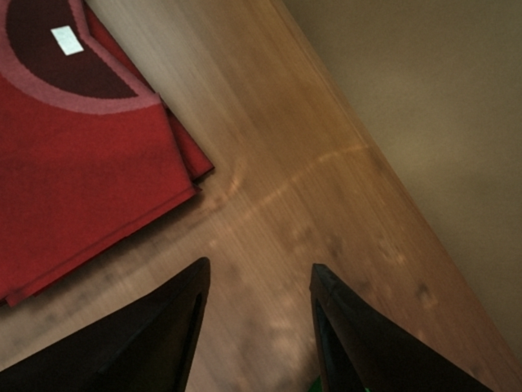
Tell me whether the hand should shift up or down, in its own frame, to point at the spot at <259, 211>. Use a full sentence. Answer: In the gripper's own frame, pointing straight at the spot at <259, 211> requires the gripper to move down.
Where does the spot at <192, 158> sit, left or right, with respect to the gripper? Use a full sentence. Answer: For alignment with the spot at <192, 158>, the direction of travel is left.
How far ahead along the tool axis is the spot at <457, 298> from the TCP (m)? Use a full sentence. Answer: Measured along the approach axis, the fingertips are short of the spot at <457, 298> by 0.100 metres.
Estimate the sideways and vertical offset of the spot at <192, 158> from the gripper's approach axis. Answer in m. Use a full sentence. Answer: The sideways and vertical offset from the gripper's axis to the spot at <192, 158> is 0.059 metres left and 0.024 metres up.
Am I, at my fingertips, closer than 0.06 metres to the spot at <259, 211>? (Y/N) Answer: N
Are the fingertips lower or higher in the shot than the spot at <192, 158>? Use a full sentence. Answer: The fingertips are lower in the shot.
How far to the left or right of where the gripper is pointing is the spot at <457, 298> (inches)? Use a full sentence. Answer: The side-to-side move that centers the gripper on the spot at <457, 298> is 7.9 inches right.
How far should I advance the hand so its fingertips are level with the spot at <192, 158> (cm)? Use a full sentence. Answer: Along where the gripper points, the separation between its tips and the spot at <192, 158> is 9.8 centimetres.
